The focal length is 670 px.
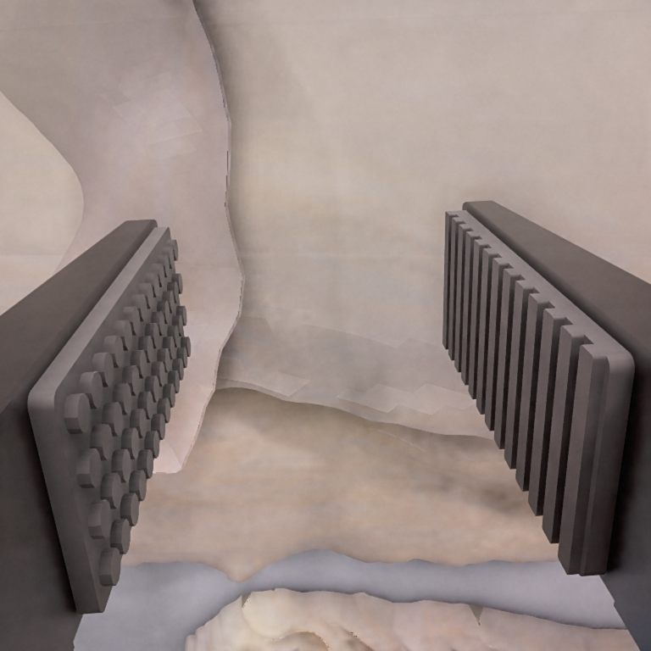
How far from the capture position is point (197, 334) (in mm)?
147

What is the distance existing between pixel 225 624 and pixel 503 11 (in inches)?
8.88

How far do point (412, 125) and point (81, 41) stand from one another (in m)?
0.072

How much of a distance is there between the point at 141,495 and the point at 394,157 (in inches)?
3.92

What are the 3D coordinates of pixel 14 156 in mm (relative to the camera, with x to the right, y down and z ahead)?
(-71, -39, 153)

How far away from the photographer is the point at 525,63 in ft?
0.448

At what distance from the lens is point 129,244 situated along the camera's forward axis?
86 millimetres

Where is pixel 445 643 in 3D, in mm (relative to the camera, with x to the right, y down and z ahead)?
(43, 115, 243)

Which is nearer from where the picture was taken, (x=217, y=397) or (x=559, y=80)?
(x=559, y=80)

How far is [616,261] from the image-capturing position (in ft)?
0.476

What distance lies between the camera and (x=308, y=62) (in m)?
0.142

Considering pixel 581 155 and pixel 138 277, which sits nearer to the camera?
pixel 138 277

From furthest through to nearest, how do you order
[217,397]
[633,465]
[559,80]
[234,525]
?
[234,525] > [217,397] > [559,80] > [633,465]

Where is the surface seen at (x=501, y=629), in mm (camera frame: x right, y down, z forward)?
(63, 110, 242)

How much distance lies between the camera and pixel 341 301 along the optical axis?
6.22 inches

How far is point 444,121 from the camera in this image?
5.59 inches

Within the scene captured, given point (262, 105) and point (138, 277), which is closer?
point (138, 277)

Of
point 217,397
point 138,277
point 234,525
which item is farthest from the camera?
point 234,525

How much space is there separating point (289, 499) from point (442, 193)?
0.418ft

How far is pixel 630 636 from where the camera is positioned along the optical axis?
24.4cm

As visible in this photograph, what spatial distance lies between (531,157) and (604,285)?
0.085 m

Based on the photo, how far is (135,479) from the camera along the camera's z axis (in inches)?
2.72

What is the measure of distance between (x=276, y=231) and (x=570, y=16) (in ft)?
0.245
